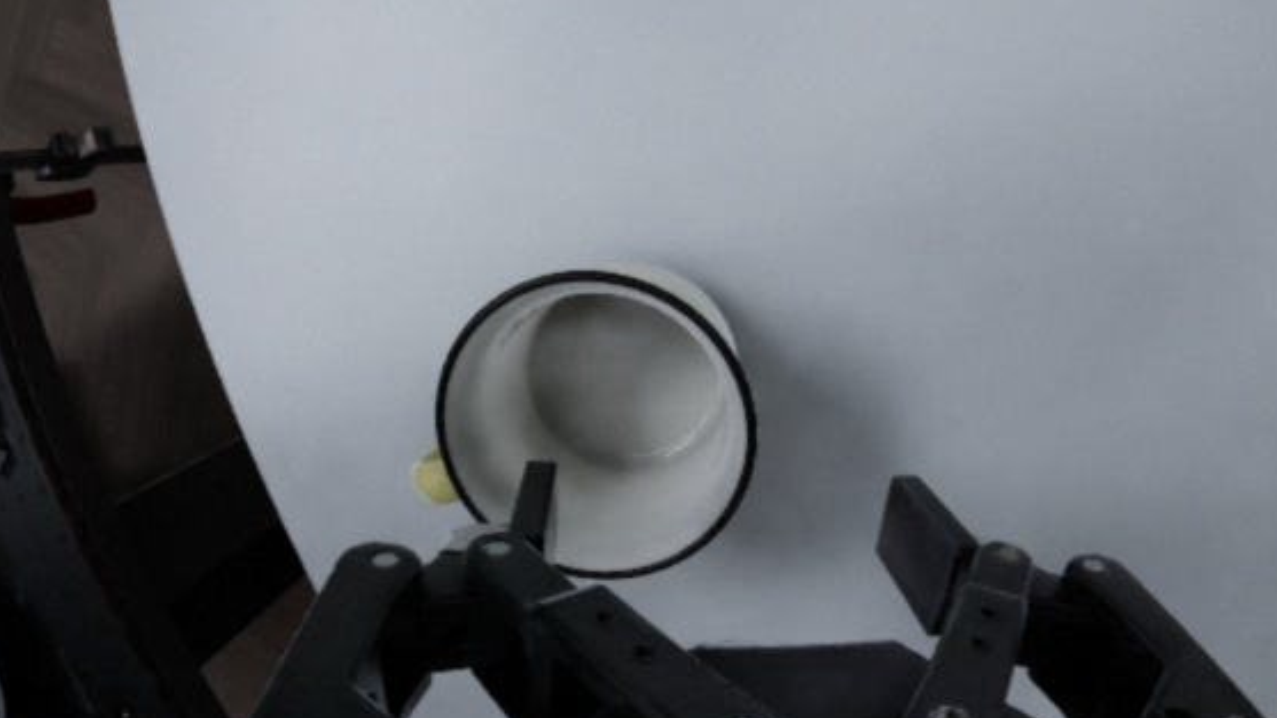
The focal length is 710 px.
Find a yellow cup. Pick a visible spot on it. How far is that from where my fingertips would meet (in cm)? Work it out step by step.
Where the fingertips would meet: at (721, 488), depth: about 17.1 cm
Yellow cup: at (617, 441), depth: about 28.7 cm
Ahead = object depth - fingertip depth = 28.7 - 17.1 = 11.6 cm
Right of the fingertips: about -1.9 cm
Down from the fingertips: about -0.2 cm
Straight-line distance = sqrt(ahead^2 + right^2 + down^2) = sqrt(11.6^2 + (-1.9)^2 + (-0.2)^2) = 11.8 cm
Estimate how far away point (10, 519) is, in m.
0.33
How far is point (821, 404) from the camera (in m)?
0.28
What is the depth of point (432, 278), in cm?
29.7
